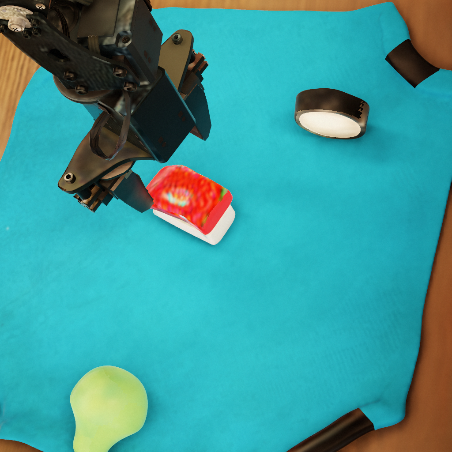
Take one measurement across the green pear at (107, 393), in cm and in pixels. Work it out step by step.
True span ≈ 4.4 cm
Endpoints: (106, 365), (111, 446)
Apparent span = √((111 − 106)² + (446 − 365)²) = 81 px
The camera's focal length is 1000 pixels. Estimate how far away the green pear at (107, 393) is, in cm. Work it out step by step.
Distance from the camera = focal length × true span / apparent span = 1000 × 4.4 / 81 = 54.3 cm
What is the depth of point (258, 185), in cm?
59.7
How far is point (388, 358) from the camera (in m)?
0.530
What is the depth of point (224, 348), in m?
0.561
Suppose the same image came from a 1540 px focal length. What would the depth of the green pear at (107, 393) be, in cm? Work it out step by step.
Distance from the camera = focal length × true span / apparent span = 1540 × 4.4 / 81 = 83.7 cm
